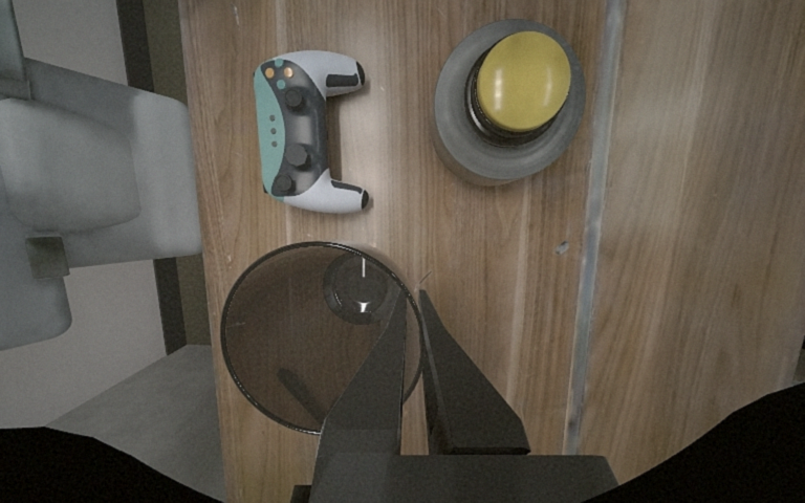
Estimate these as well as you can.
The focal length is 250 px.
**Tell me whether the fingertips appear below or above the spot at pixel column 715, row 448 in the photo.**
above

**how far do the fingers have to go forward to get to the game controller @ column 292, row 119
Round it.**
18 cm

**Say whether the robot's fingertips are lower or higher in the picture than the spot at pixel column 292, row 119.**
lower

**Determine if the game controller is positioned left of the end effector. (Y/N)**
Y

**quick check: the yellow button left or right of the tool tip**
right

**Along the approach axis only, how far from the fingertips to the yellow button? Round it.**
14 cm

